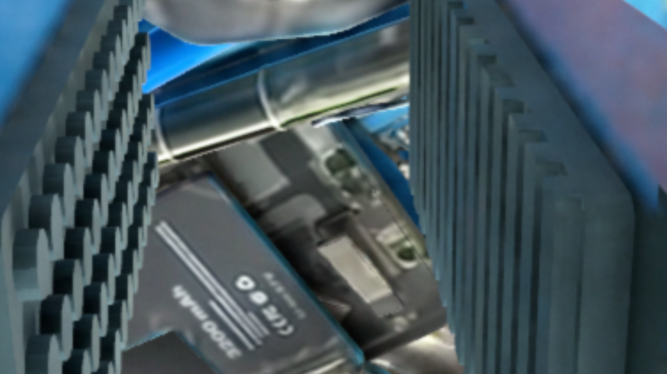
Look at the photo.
In this image, the depth of the gray screwdriver at pixel (181, 123) is roughly 0.257 m.
The distance between the lens and the point at (220, 89) is 0.256 m.
Measured from the camera, the point at (364, 208) is 0.274 m away.
Of the point at (382, 289) and the point at (481, 327), nearest the camera position is the point at (481, 327).
The range from the camera to the point at (226, 353) is 0.288 m.
The point at (178, 185) sits 0.263 m from the camera.
In camera coordinates, the point at (320, 282) has a depth of 0.285 m.
The 3D distance between the gray screwdriver at pixel (181, 123) and the point at (178, 185) comes to 0.014 m.
